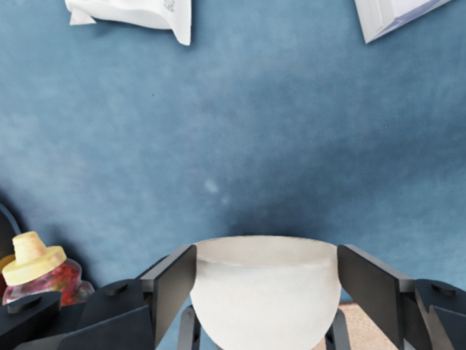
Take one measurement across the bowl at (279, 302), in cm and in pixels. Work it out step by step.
True size ≈ 8.3 cm
Opposite edges: (191, 299), (339, 299)
Size in the image = 339 - 191 = 148 px
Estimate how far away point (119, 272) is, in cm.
20.4
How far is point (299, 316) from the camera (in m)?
0.076
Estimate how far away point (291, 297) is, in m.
0.075
